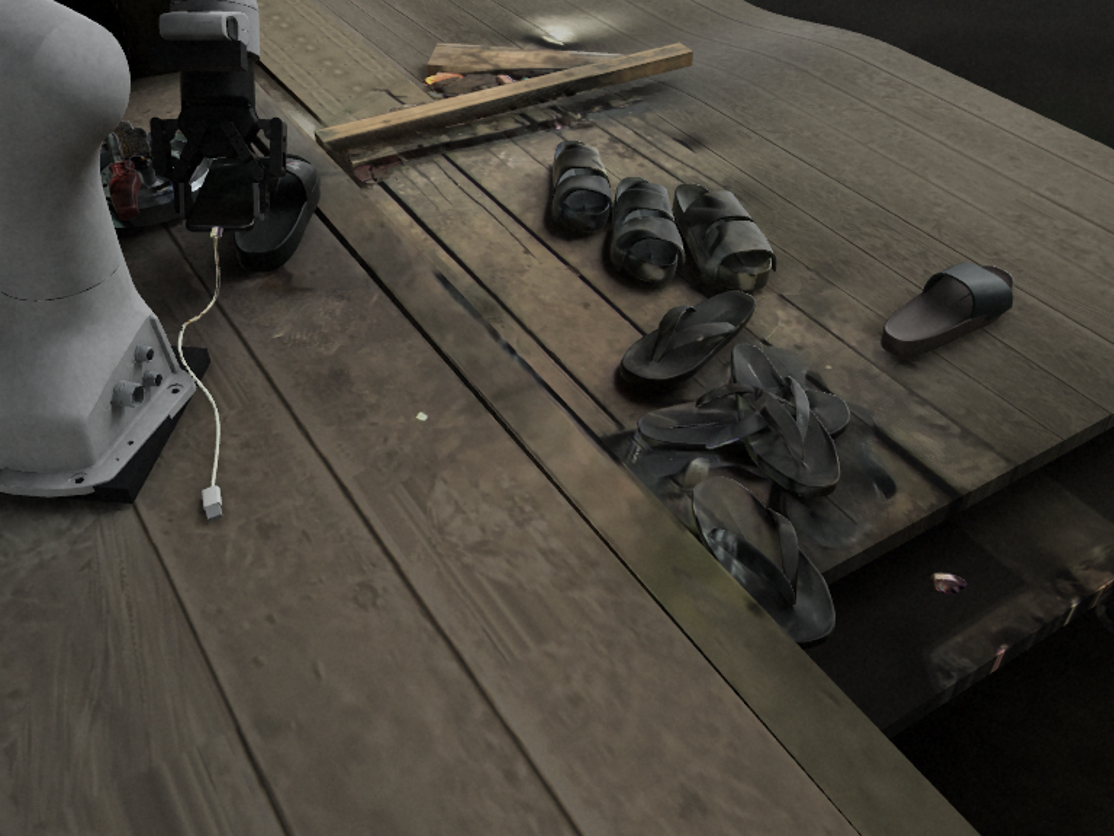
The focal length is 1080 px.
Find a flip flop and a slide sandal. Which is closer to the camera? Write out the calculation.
Flip flop: at (813, 472), depth ~ 122.7 cm
Slide sandal: at (930, 318), depth ~ 146.3 cm
Comparison: 122.7 < 146.3
Closer to the camera: flip flop
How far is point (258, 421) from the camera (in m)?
1.050
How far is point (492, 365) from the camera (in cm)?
111.3
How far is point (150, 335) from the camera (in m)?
1.018
